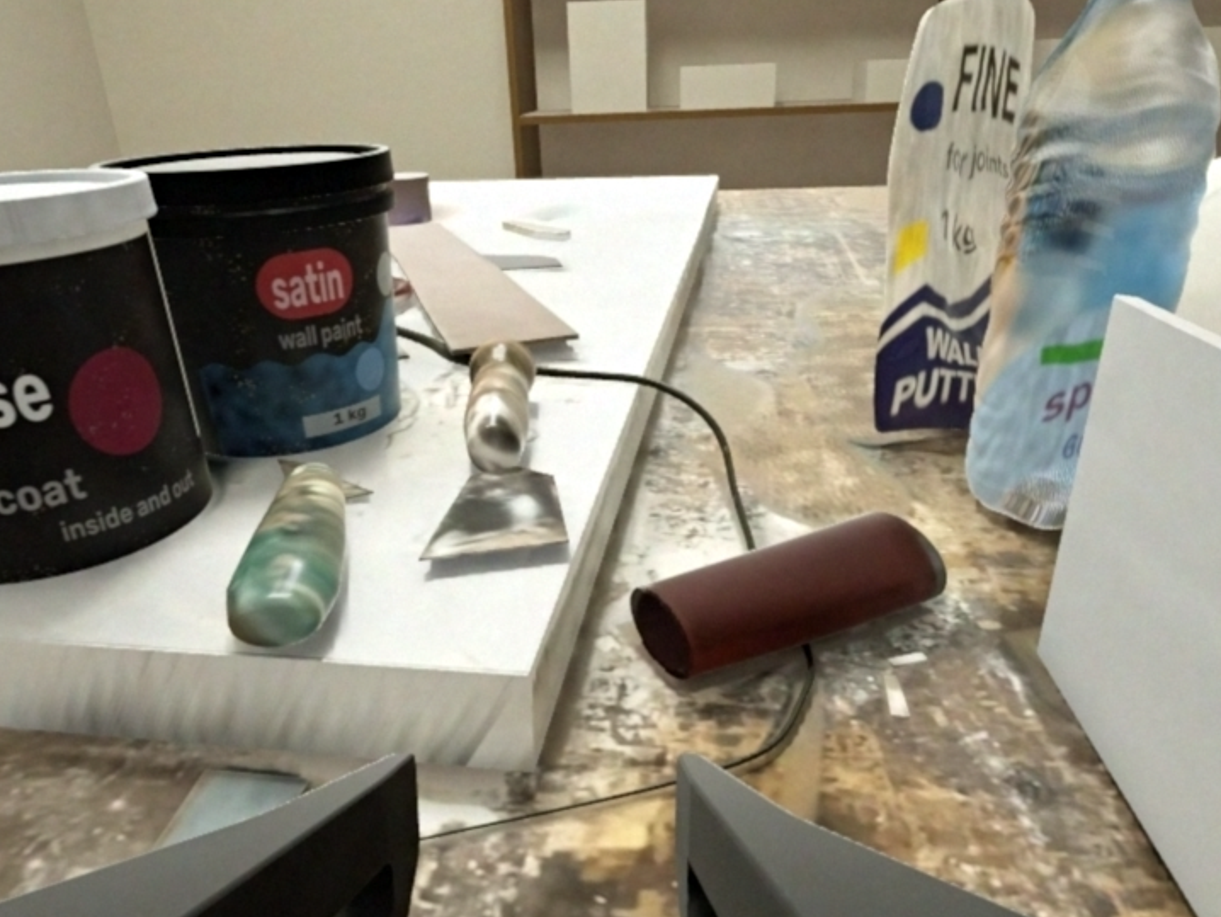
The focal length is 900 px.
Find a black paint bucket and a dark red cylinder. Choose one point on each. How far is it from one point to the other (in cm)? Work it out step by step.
Black paint bucket: at (82, 383), depth: about 29.5 cm
Dark red cylinder: at (822, 601), depth: about 30.3 cm
Gap in the image plane: about 25.4 cm
Depth gap = 30.3 - 29.5 = 0.8 cm
Distance = sqrt(gap in the image plane^2 + depth gap^2) = sqrt(25.4^2 + 0.8^2) = 25.4 cm
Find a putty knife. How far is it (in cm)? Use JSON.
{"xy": [310, 518], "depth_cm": 29.6}
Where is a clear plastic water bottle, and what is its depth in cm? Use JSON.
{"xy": [1085, 210], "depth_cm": 32.7}
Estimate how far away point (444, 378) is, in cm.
49.4
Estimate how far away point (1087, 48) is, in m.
0.318
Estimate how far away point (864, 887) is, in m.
0.062
